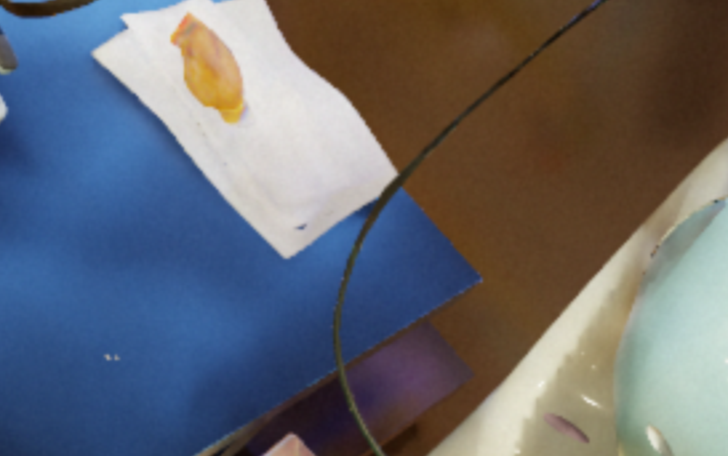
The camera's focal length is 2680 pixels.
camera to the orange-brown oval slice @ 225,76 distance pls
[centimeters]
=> 181
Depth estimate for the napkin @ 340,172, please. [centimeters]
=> 184
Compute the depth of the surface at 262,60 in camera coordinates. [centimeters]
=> 187
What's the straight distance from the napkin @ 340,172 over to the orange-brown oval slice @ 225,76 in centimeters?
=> 10
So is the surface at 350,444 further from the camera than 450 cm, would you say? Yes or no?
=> No.
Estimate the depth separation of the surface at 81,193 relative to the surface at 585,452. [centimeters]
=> 51
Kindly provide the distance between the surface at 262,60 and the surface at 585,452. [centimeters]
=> 81
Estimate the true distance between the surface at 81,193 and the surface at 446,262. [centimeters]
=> 34
